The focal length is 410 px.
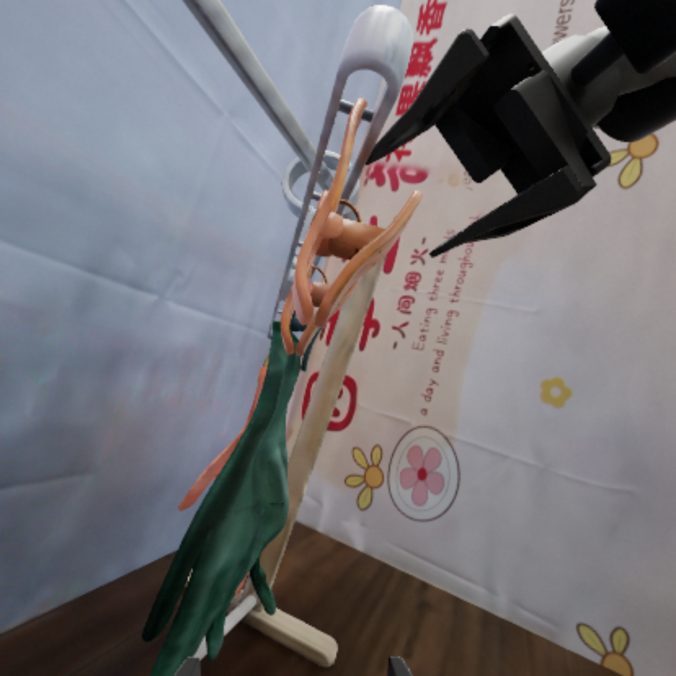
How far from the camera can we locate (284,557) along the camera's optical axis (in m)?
0.62

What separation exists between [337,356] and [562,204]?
0.28 meters

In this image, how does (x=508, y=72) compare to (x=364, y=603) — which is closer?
(x=508, y=72)

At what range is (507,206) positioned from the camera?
9.20 inches

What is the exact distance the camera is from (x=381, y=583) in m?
0.63

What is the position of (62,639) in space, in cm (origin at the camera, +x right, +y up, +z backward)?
(-26.3, -28.4, -36.5)

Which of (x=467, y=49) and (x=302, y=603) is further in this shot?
(x=302, y=603)

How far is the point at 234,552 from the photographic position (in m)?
0.21

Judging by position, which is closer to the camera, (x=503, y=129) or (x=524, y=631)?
(x=503, y=129)

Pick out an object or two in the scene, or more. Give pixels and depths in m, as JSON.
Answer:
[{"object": "white plastic hanger", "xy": [373, 43], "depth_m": 0.097}, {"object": "green glove", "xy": [255, 482], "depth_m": 0.225}]

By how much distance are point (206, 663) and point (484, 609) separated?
43.8cm

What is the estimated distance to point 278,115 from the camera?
230 mm

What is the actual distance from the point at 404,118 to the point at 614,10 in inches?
3.83

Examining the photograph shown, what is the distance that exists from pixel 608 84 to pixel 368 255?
0.789 feet

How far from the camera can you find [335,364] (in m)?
0.47

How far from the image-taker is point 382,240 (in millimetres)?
109

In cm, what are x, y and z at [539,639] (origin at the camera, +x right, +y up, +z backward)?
(27.7, -42.3, -60.5)

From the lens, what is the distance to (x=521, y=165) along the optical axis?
0.922 feet
